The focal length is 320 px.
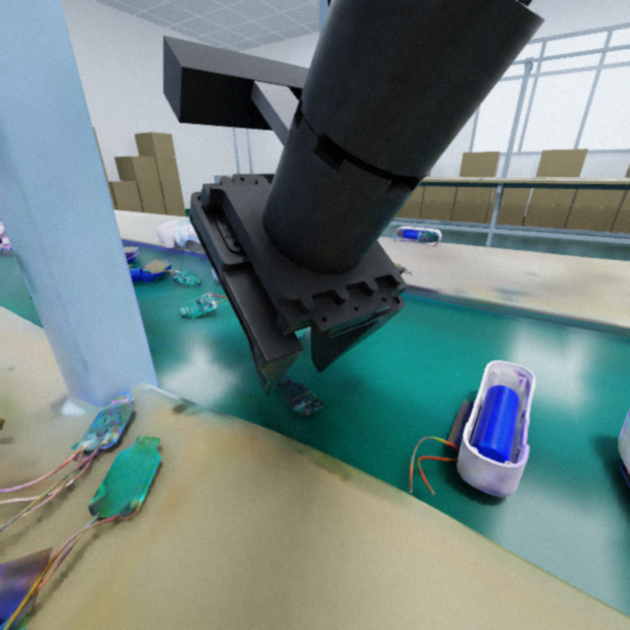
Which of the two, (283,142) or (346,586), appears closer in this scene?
(346,586)

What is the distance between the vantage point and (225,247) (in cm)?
16.0

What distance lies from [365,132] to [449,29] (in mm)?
30

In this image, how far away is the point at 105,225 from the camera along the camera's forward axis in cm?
18.8

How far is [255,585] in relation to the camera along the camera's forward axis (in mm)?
116

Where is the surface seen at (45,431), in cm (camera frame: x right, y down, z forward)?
(-15.7, 6.8, 18.5)

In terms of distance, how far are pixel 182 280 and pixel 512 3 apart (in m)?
0.43

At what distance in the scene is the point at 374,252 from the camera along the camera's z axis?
0.571ft

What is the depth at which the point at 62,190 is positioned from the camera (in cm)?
16.5

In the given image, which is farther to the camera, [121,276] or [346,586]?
[121,276]

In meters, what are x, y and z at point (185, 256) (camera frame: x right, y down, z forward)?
(-0.244, -0.111, 0.596)

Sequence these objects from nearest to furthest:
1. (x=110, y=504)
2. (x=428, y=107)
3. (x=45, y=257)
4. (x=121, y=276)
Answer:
(x=428, y=107) < (x=110, y=504) < (x=45, y=257) < (x=121, y=276)

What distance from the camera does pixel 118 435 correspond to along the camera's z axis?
0.570 ft

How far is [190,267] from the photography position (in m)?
0.53

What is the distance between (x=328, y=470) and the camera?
159mm

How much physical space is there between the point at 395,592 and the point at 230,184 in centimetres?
18.5

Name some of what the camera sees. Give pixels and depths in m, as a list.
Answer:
- shell [494,480]: 0.142 m
- electronic component [130,494]: 0.143 m
- circuit board [302,395]: 0.225 m

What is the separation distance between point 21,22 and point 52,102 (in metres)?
0.03
